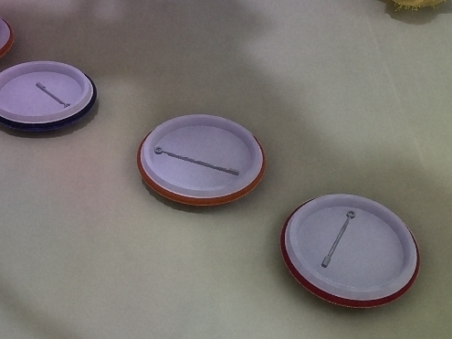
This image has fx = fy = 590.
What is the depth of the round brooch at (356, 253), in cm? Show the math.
Physical size ≈ 5.0 cm
Edges: (286, 219), (413, 282)
Size in the image = √((413 − 286)² + (282 − 219)²) = 142 px
Distance = focal length × physical size ÷ size in the image = 590 × 5.0 ÷ 142 = 20.8 cm
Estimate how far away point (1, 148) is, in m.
0.229
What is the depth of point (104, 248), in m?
0.201
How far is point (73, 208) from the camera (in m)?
0.212
